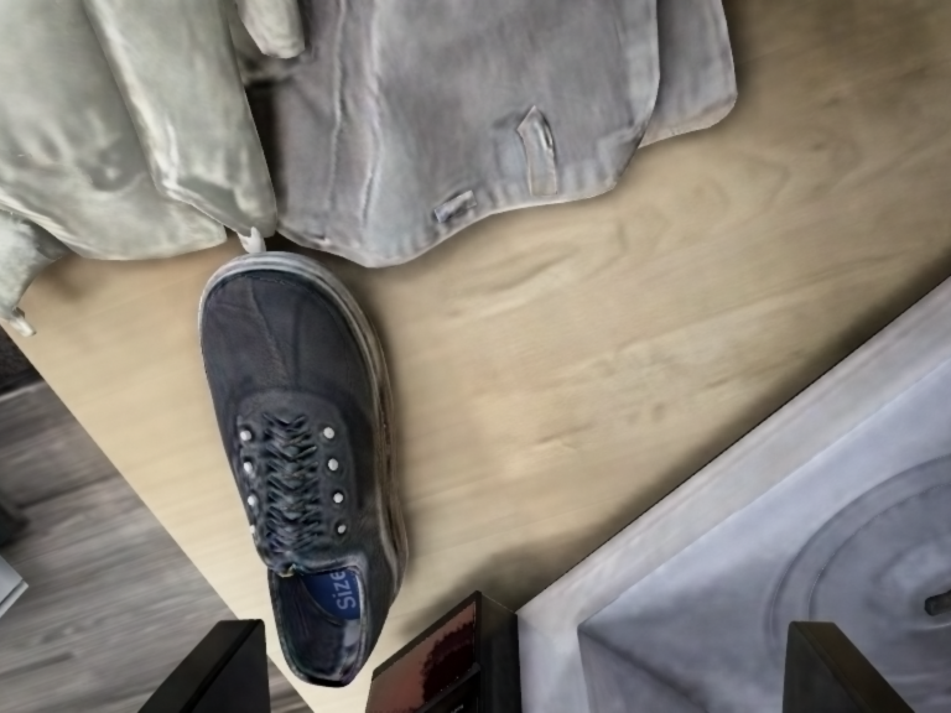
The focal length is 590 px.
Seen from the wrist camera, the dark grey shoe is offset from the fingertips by 92mm left.
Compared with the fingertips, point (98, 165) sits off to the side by 165mm left.
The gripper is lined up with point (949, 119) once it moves 199mm right and 132mm up.
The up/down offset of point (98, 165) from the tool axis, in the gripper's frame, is 105mm up.
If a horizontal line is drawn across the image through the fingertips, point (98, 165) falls above it.
